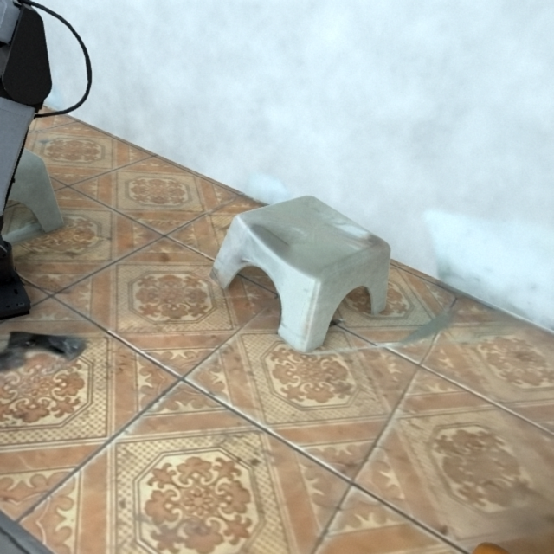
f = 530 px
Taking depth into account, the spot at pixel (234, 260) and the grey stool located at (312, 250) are 16.8 centimeters apart.
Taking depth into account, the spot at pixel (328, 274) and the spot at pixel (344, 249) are 8.5 centimeters apart.
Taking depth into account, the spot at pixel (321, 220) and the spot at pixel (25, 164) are 58.3 centimeters apart.
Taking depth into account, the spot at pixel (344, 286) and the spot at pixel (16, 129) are 58.1 centimeters apart.
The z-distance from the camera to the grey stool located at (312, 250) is 94.0 centimeters.
